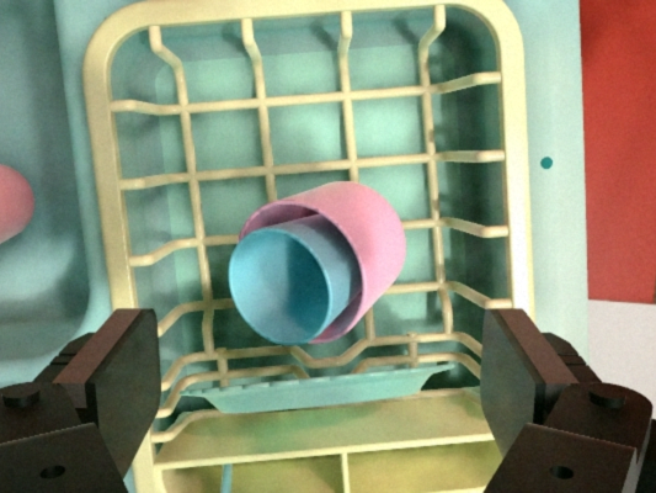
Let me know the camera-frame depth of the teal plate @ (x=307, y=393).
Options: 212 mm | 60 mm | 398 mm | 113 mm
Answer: 212 mm
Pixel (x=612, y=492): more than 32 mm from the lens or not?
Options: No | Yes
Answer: Yes
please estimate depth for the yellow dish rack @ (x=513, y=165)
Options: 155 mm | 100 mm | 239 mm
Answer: 239 mm
